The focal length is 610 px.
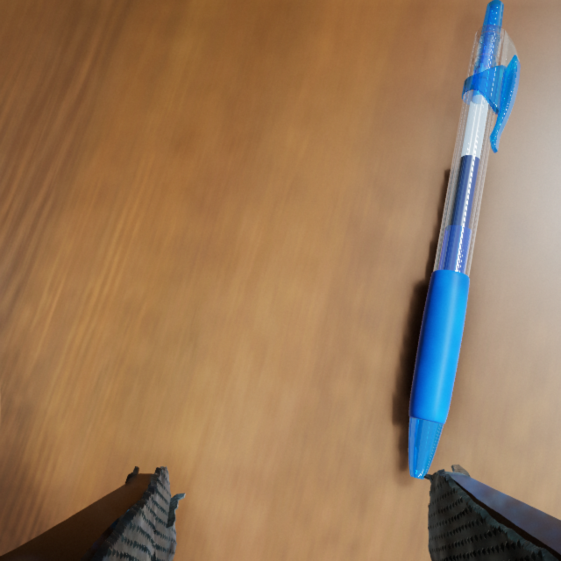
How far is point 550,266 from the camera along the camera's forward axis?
0.175m

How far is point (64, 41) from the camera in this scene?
9.01 inches

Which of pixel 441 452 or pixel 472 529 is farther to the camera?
pixel 441 452

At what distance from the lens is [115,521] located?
0.195 feet

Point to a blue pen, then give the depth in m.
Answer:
(485, 67), 0.183 m

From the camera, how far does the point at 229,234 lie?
0.196 metres

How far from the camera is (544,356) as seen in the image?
0.555ft

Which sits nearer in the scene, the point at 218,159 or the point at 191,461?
the point at 191,461

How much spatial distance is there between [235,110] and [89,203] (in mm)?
59

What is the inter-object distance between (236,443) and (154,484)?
10.8 cm

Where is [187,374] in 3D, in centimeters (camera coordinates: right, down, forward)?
(-2.9, 2.9, 18.7)

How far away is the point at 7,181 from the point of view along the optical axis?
0.218m

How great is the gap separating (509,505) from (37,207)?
18.9 centimetres

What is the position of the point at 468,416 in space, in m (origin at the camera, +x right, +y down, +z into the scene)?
(0.052, 0.038, 0.169)

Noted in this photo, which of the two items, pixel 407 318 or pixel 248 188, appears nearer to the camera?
pixel 407 318

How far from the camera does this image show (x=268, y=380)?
0.597ft

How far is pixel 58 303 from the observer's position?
0.201 meters

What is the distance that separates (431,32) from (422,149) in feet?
0.138
